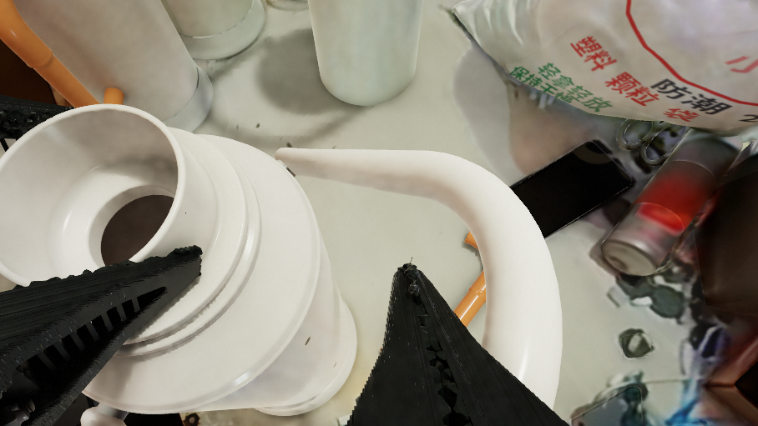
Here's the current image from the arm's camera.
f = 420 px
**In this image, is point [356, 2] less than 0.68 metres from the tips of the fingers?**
Yes

